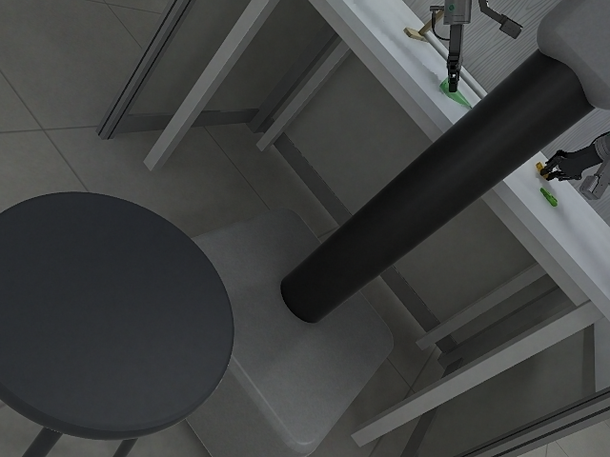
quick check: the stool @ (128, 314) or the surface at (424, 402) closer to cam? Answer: stool @ (128, 314)
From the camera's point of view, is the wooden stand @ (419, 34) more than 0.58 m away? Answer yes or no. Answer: Yes.
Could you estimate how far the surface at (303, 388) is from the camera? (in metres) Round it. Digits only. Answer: 1.0
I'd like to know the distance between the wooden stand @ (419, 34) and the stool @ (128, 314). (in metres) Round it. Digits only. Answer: 1.1
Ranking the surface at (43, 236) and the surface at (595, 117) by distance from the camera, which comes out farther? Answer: surface at (595, 117)
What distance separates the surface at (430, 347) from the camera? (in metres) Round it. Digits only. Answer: 1.8
